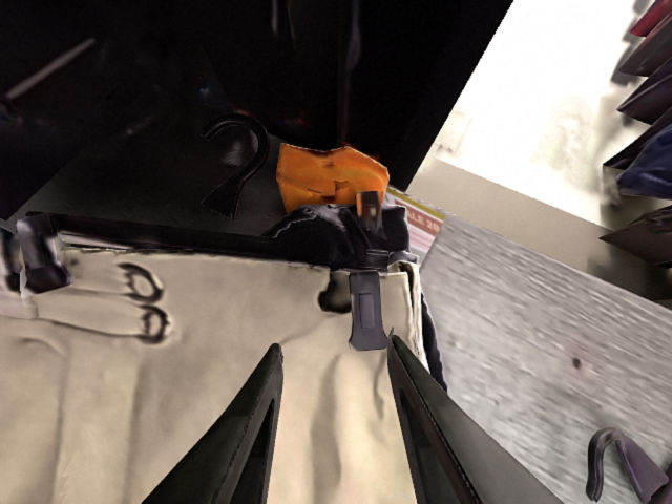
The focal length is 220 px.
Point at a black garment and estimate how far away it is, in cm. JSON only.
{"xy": [340, 248], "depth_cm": 17.1}
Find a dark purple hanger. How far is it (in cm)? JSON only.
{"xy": [645, 471], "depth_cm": 18.9}
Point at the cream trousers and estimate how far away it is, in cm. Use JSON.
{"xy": [416, 294], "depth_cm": 18.5}
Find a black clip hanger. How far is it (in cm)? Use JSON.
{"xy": [35, 243], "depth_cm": 15.6}
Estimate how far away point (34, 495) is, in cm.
16.6
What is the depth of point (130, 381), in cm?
18.7
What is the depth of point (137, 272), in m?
0.169
